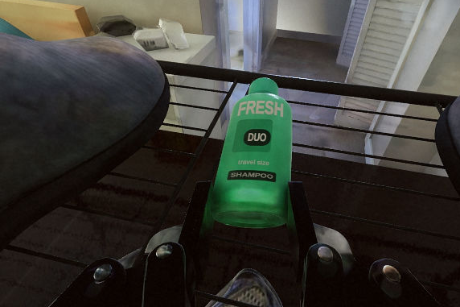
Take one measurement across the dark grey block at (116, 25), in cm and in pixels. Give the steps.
Physical size ≈ 9.0 cm
Endpoints: (116, 15), (116, 37)
Size in pixels = 37 − 15 = 22 px
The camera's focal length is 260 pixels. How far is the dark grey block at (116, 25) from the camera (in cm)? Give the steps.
Depth = focal length × physical size ÷ size in pixels = 260 × 9.0 ÷ 22 = 106.4 cm
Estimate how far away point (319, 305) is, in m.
0.070
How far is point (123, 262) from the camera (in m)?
0.219
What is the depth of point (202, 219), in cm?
10.0
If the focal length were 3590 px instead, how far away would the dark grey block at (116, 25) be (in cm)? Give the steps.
Depth = focal length × physical size ÷ size in pixels = 3590 × 9.0 ÷ 22 = 1468.6 cm
